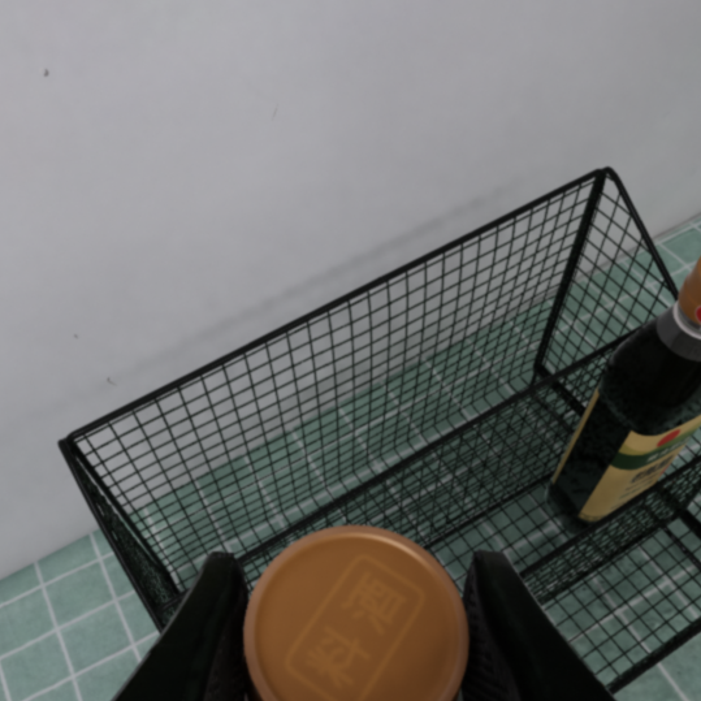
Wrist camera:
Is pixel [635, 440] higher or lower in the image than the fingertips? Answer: Higher
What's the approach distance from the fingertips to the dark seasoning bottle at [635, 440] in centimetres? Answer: 23.7cm
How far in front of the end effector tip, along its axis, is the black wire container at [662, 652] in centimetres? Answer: 17.4cm
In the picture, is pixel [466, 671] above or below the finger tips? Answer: Below
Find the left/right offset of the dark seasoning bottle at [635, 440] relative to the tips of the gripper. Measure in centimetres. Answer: Right by 16.5cm
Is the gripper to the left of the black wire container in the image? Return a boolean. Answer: True
